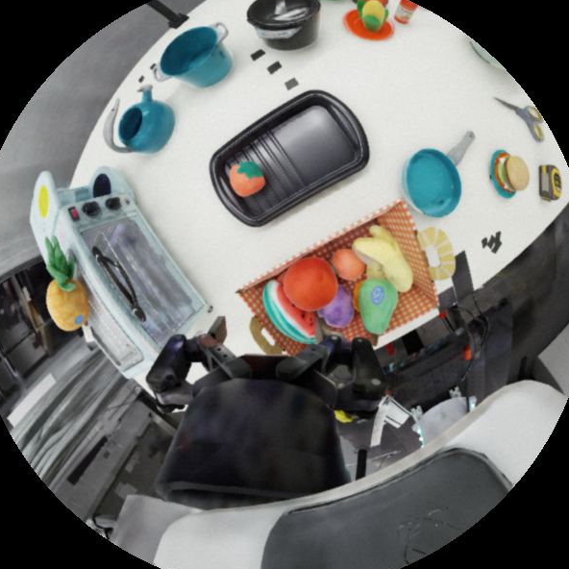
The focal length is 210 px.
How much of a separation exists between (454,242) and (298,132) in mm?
344

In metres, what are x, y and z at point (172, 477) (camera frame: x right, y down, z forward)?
(-0.032, 0.056, 0.038)

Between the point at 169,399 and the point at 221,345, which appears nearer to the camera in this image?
the point at 169,399

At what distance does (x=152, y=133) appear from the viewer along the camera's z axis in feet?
0.88

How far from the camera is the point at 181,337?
0.477ft

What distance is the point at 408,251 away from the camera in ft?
0.92

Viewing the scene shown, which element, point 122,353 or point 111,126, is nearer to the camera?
point 111,126

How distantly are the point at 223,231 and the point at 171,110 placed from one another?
0.28 m

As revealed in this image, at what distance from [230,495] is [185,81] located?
47.0 cm

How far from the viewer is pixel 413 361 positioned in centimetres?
38.3

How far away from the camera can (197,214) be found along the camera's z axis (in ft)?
1.24

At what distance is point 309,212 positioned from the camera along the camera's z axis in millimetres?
344

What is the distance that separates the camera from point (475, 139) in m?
0.22

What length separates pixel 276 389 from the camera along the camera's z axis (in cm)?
7.3

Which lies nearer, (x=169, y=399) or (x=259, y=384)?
(x=259, y=384)

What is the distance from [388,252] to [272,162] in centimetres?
23.1

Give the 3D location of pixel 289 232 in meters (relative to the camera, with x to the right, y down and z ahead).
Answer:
(0.009, -0.091, 0.364)
